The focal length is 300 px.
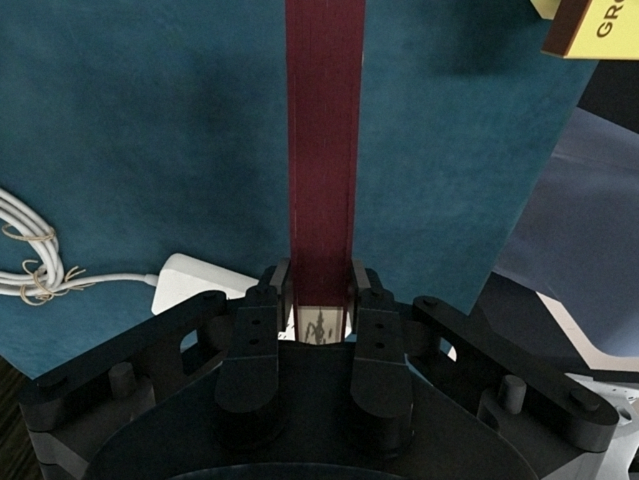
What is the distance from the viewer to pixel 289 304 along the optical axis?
13.9 cm

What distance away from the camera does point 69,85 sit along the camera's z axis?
0.756ft

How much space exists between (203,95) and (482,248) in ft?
1.013

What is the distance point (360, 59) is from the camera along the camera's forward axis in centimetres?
9.2

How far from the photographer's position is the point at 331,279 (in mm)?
152

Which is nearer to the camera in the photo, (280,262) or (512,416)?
(512,416)

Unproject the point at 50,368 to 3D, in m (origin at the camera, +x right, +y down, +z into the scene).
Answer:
(-0.456, 0.217, 0.509)

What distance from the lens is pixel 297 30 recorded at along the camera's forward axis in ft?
0.291

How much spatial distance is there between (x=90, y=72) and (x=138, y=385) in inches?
9.90

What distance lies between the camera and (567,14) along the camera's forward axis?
5.34 inches

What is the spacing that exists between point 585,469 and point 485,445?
0.028 m

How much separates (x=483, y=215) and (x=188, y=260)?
1.030 feet

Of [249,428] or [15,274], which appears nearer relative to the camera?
[249,428]

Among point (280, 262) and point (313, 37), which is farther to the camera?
point (280, 262)

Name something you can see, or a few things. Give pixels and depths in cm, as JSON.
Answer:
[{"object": "coiled power cord", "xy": [49, 254], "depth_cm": 31.9}]

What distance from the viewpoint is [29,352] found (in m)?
0.477

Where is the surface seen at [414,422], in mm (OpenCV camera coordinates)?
(20, 38, 62)

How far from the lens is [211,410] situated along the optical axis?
0.064 meters
